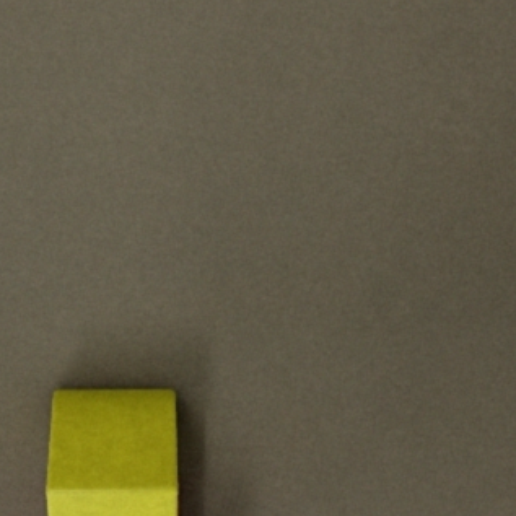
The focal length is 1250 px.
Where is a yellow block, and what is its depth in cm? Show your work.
Location: (116, 497)
Endpoints: (47, 476), (177, 476)
Apparent size = 177 - 47 = 130 px
Physical size ≈ 4.9 cm
Depth = focal length × physical size / apparent size = 1250 × 4.9 / 130 = 47.1 cm
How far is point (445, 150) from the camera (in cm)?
43.3
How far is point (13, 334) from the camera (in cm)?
48.8
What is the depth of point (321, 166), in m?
0.437
